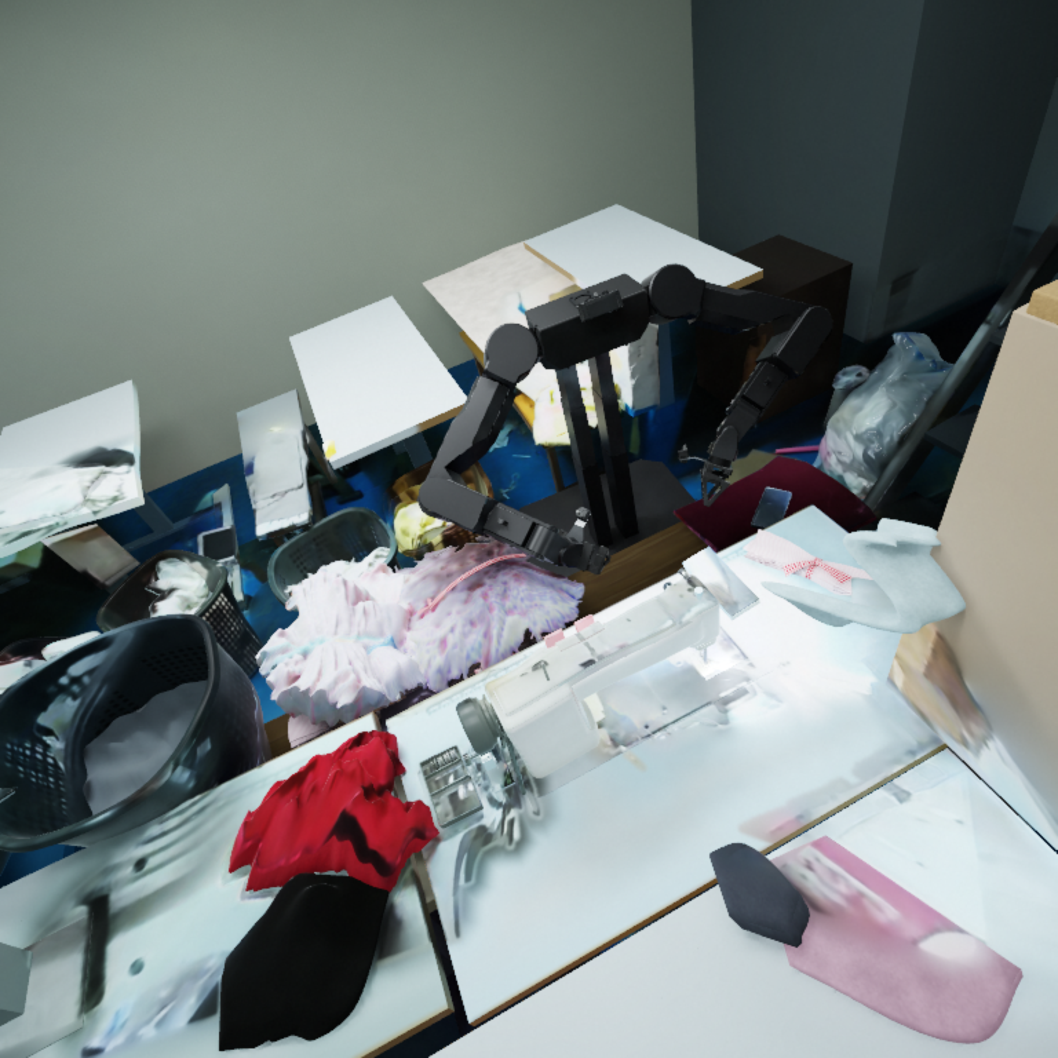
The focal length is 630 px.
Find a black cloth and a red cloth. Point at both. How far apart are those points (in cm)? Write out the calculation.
Black cloth: at (273, 967), depth ≈ 96.3 cm
Red cloth: at (347, 824), depth ≈ 104.7 cm
Offset across the image ≈ 20.1 cm
Depth offset = 104.7 - 96.3 = 8.4 cm
Total distance = √(offset across the image² + depth offset²) = √(20.1² + 8.4²) = 21.8 cm
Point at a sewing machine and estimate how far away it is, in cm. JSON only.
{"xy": [644, 695], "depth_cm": 118.0}
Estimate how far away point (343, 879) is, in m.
1.036
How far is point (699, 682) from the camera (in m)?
1.173
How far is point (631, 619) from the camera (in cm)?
104.8
